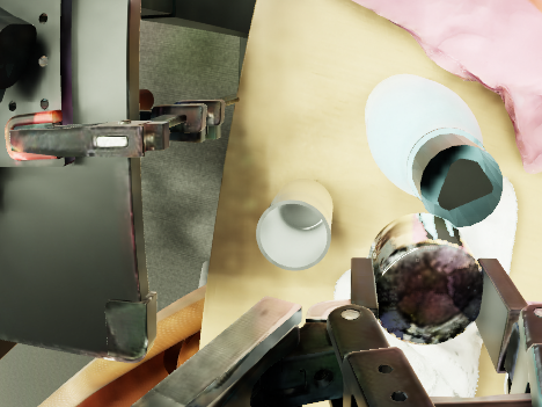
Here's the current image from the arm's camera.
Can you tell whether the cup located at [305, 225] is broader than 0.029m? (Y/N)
Y

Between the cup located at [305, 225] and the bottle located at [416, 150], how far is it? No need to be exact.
0.27m

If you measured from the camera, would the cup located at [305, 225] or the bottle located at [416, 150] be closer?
the bottle

